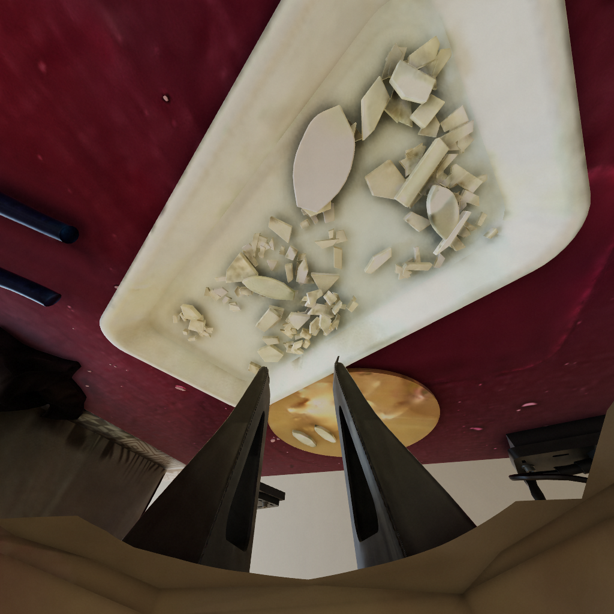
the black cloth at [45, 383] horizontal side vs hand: left
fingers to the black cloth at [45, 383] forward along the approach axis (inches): 2.4
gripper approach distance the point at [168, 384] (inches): 2.6
